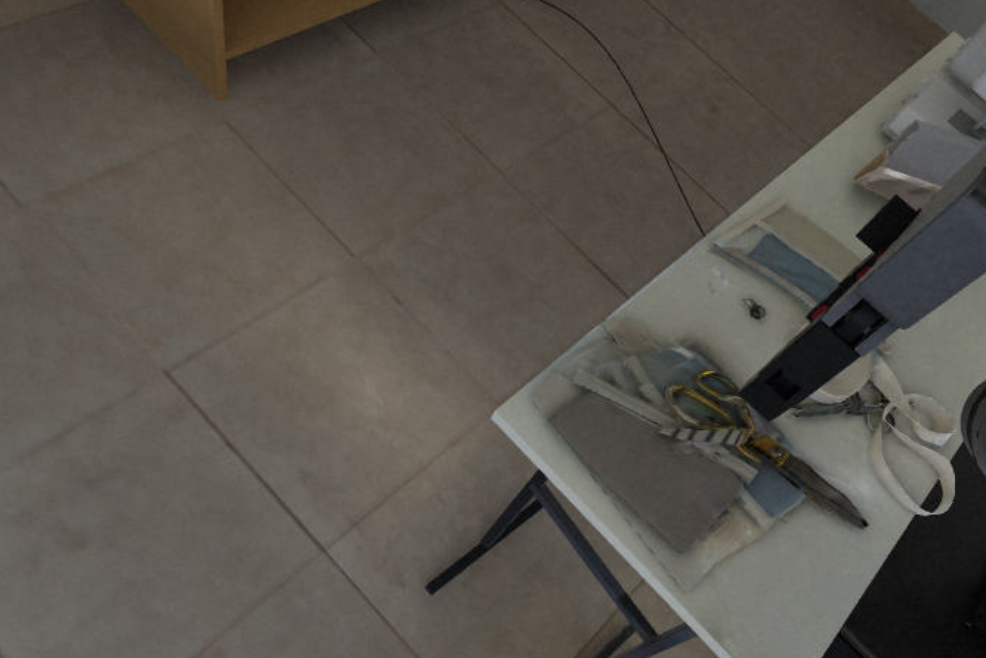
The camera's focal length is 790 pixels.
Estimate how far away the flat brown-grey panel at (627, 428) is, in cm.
79.0
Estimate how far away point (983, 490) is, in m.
1.392
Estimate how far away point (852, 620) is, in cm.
119.5
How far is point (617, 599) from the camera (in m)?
1.155
